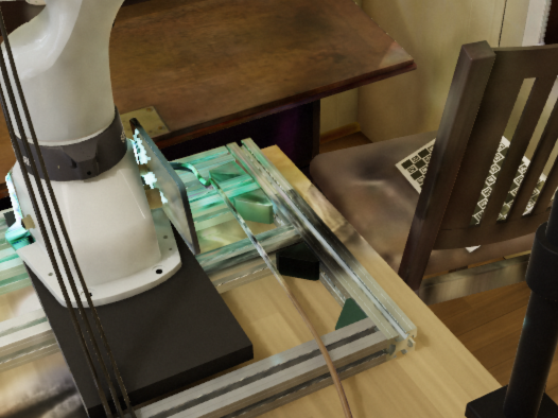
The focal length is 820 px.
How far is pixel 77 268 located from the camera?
0.754 meters

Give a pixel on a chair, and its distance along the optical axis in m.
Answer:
[421, 229], 1.260 m

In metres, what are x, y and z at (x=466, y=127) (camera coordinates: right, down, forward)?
(0.248, -0.107, 1.098)

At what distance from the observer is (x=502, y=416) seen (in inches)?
31.04

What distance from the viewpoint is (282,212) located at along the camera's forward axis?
102.4 centimetres

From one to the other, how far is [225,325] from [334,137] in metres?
1.733

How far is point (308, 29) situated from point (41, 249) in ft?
2.169

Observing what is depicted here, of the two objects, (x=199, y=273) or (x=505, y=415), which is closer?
(x=505, y=415)

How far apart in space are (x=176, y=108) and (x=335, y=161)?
0.493 m

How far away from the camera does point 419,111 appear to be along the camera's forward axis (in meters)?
2.240

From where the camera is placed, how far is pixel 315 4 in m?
1.459

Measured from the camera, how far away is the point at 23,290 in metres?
0.978

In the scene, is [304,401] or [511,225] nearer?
[304,401]

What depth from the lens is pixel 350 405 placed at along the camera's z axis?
0.827 meters

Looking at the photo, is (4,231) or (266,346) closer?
(266,346)

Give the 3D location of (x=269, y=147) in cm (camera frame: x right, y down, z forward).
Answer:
(-1.3, -8.8, 120.4)

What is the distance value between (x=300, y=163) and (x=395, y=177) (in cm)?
28.5

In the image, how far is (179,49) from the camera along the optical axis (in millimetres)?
1350
